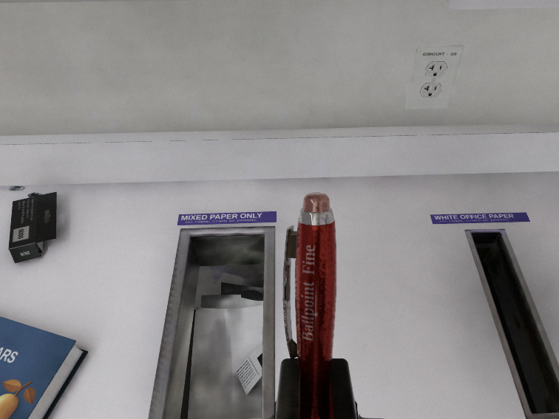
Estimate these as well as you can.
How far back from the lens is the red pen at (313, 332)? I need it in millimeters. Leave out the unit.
140

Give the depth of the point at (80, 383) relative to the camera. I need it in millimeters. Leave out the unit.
643

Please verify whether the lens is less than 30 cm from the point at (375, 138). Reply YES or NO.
NO.

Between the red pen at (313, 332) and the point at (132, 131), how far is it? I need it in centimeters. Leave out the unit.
75.6

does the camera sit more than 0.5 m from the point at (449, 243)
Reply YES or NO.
YES.

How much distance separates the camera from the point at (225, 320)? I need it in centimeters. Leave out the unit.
82.6

